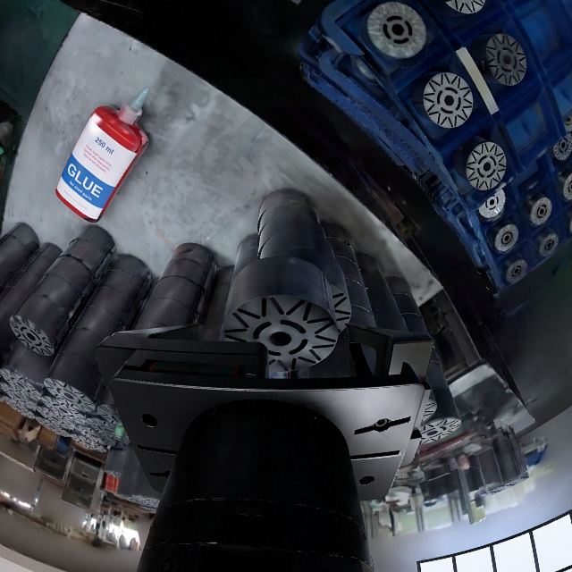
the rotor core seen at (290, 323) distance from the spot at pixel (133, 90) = 34.7 cm
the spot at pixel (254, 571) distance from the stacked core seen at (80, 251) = 44.6 cm
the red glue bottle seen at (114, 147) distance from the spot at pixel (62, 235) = 23.6 cm
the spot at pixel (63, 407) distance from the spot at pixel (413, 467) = 43.7 cm
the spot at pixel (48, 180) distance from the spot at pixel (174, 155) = 23.3 cm
